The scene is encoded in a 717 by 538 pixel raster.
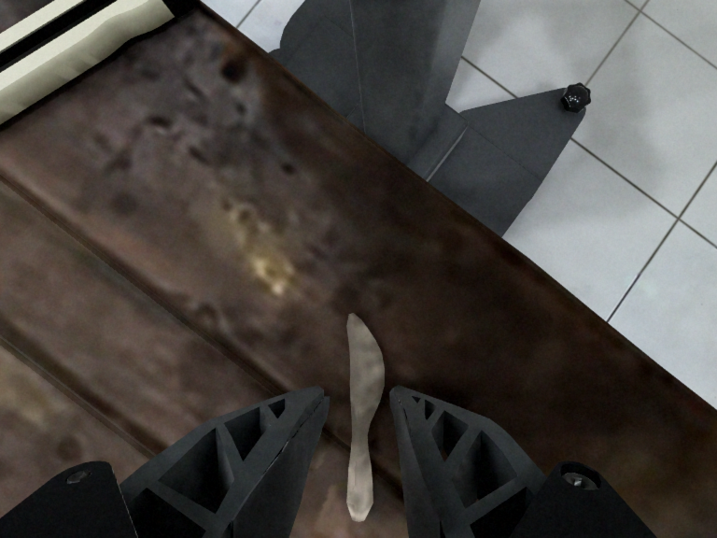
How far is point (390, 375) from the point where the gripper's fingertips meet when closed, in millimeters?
14

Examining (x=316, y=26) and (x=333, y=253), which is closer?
(x=333, y=253)

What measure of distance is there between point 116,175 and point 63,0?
5.5 centimetres

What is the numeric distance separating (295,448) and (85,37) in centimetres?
14.2

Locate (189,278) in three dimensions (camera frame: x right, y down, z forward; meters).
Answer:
(-0.057, 0.003, 0.128)

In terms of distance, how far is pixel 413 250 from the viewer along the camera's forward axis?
0.402 feet

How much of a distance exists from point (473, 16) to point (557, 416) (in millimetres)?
479

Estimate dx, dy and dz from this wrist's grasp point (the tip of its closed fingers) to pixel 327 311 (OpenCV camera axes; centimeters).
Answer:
(-1.1, -2.9, 0.7)

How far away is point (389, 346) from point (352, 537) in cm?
6.6

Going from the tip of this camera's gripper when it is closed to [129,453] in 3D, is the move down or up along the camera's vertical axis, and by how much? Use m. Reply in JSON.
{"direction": "down", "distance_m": 0.018}

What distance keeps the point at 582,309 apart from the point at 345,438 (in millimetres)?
95

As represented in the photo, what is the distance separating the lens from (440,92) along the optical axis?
543 millimetres

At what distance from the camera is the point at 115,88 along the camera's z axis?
13.2 cm

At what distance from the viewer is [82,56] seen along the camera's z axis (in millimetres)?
126

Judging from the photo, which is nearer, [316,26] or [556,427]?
[556,427]

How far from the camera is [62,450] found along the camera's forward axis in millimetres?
128

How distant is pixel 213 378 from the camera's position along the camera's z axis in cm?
12.5

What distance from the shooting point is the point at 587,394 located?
0.12m

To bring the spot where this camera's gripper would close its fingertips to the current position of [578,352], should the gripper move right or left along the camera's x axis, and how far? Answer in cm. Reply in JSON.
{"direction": "right", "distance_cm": 7.8}

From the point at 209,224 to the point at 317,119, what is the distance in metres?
0.05

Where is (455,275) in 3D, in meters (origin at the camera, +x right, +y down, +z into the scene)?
(0.035, 0.002, 0.121)

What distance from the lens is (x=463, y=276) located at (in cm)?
12.1

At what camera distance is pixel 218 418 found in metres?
0.09

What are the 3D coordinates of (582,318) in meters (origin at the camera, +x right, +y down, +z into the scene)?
(0.081, 0.018, 0.117)
